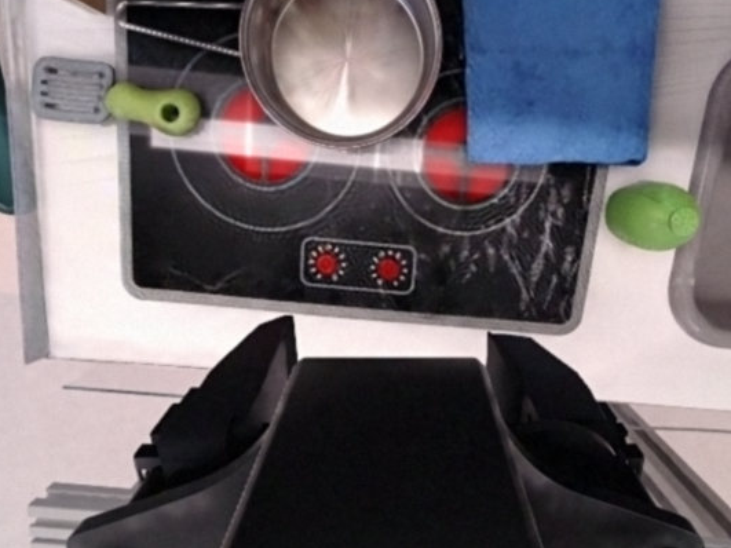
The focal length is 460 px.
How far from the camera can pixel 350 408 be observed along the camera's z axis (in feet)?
0.182

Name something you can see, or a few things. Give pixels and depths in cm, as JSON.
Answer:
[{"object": "spatula", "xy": [145, 106], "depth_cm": 25.0}, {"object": "silver metal pot", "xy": [313, 68], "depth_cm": 25.1}]

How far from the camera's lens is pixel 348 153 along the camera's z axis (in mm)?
260

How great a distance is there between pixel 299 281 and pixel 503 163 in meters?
0.136

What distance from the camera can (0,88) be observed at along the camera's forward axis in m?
0.790

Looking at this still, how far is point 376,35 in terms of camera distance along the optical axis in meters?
0.245

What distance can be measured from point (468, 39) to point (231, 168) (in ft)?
0.482

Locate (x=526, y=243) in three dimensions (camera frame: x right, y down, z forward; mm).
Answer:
(95, -18, 264)

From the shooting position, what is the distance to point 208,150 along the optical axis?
0.265 meters

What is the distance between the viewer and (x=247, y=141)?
10.35 inches

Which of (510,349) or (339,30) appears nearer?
(510,349)

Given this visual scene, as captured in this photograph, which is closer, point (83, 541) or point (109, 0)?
point (83, 541)

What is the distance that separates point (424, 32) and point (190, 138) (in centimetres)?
14.0

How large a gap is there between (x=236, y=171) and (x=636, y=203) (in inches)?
8.55

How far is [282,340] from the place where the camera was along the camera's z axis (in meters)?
0.121

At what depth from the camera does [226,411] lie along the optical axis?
0.093m

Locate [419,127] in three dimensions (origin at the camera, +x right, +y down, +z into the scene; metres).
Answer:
(0.030, -0.082, 0.255)

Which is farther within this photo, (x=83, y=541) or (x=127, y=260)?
(x=127, y=260)
